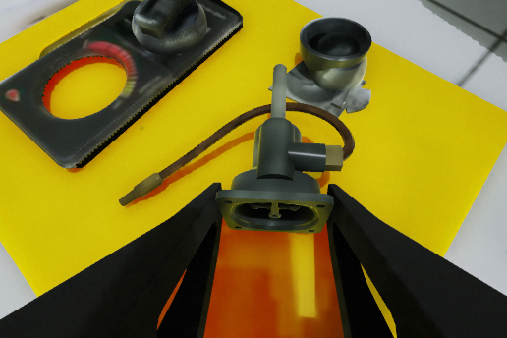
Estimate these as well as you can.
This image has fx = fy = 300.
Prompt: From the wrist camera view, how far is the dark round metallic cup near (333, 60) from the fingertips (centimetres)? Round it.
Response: about 7 cm

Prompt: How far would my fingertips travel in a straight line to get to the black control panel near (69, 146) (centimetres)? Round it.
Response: about 10 cm

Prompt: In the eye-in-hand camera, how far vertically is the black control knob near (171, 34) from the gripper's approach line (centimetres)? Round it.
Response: 5 cm up

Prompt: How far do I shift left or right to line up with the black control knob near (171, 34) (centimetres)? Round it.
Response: 5 cm left

